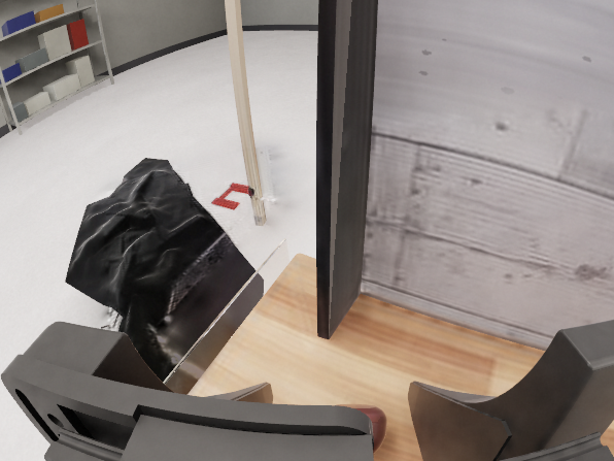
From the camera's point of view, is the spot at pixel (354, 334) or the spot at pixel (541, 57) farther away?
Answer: The spot at pixel (354, 334)
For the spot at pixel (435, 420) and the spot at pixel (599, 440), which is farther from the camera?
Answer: The spot at pixel (435, 420)
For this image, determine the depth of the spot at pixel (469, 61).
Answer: About 0.110 meters
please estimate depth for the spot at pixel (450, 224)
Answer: About 0.161 meters
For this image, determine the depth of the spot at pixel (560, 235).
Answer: About 0.130 meters
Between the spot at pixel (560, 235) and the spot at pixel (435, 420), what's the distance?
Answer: About 0.102 meters
